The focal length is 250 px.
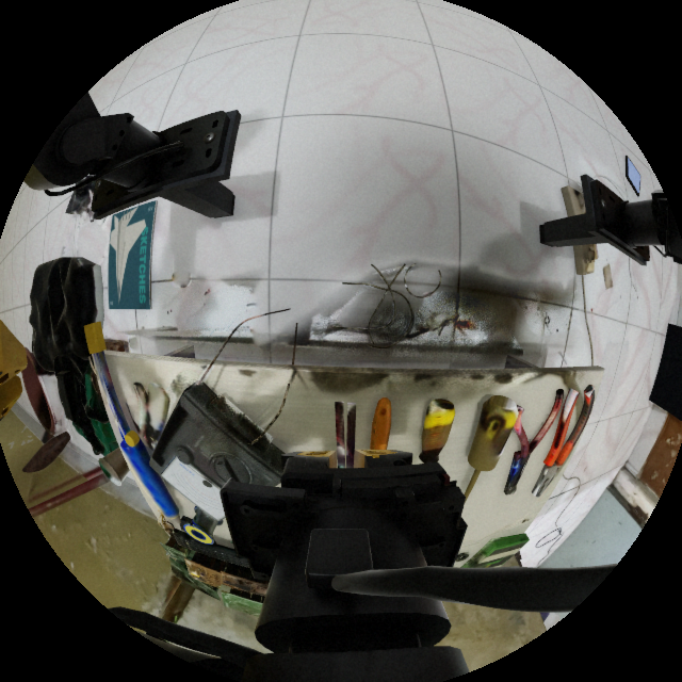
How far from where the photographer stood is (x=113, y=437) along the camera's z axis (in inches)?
17.36

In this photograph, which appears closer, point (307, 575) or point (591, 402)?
point (307, 575)

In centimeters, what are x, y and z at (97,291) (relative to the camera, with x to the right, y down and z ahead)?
(-57.4, -11.7, 36.5)

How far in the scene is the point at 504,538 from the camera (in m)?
0.285

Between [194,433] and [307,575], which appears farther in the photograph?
[194,433]

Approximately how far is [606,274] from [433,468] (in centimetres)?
71.6

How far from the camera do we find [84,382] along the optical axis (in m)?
0.394

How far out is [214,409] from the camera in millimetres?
199

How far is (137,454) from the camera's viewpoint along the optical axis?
0.728ft

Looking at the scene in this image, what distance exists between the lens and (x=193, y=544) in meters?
0.263

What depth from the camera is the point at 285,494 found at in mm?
75

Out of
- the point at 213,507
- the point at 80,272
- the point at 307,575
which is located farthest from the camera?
the point at 80,272

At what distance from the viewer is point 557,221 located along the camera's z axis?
28.3 cm

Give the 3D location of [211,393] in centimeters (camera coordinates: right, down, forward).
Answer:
(-12.7, 5.2, 21.4)

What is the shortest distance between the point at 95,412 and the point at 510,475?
2.840 ft

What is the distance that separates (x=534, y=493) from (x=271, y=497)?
42.4 cm

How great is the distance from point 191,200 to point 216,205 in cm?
4.8
